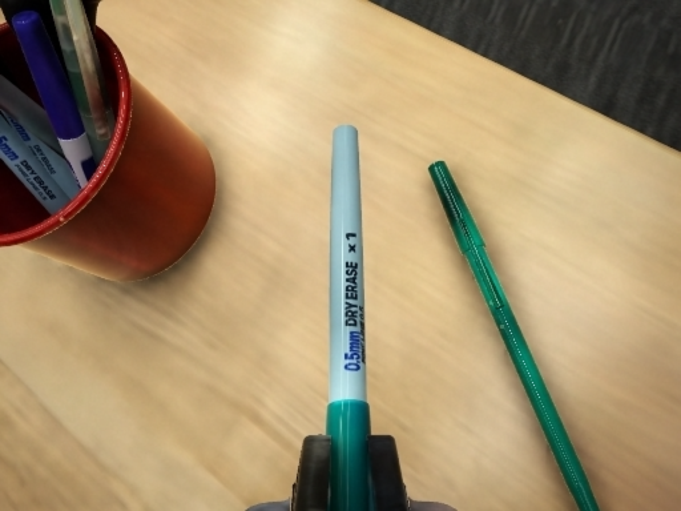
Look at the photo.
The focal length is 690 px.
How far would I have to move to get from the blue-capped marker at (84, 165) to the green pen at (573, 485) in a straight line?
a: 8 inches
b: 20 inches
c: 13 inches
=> a: 8 inches
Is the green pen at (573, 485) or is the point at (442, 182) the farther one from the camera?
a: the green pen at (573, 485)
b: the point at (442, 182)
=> b: the point at (442, 182)
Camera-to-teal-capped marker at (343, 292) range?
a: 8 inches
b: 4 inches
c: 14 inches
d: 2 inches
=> a: 8 inches
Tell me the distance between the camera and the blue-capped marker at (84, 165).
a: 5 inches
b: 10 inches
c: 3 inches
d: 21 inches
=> b: 10 inches
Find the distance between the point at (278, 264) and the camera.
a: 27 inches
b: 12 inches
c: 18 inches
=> b: 12 inches
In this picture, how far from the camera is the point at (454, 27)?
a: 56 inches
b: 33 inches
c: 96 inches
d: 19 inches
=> a: 56 inches
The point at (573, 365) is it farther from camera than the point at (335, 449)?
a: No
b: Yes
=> b: Yes
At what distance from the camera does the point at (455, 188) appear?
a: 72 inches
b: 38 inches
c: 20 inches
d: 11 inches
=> d: 11 inches
